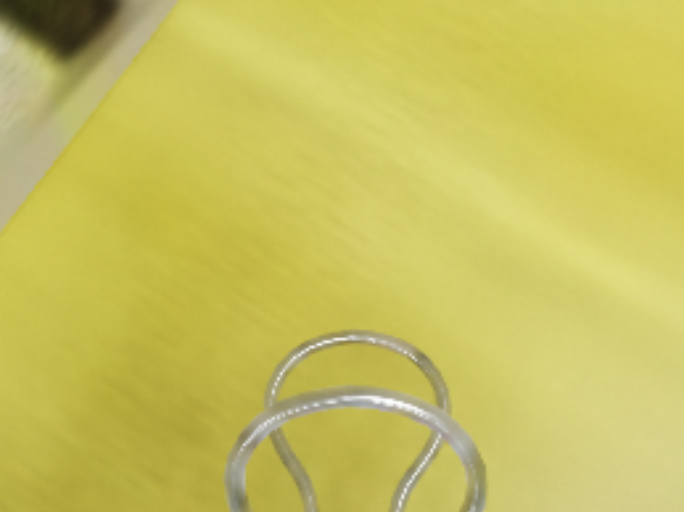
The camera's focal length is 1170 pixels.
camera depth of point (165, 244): 140 mm.
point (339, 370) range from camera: 135 mm.
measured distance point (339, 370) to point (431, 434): 13 mm.
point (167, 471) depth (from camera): 132 mm.
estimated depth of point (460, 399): 134 mm.
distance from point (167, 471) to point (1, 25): 52 mm.
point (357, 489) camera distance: 132 mm.
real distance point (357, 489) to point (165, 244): 37 mm.
